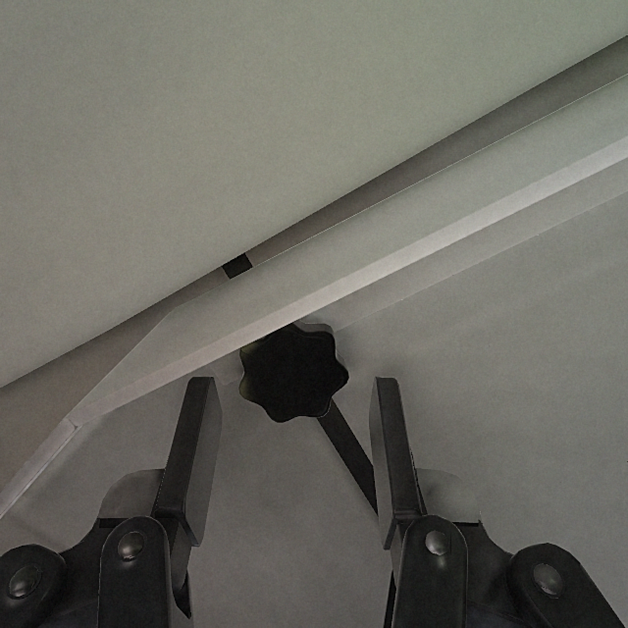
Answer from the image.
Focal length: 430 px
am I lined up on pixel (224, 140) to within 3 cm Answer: No.
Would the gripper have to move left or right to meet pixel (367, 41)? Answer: right
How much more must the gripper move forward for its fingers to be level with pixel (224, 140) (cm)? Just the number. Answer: 2.8
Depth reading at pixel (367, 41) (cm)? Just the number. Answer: 9.7
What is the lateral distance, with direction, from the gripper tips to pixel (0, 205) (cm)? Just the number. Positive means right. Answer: -7.3
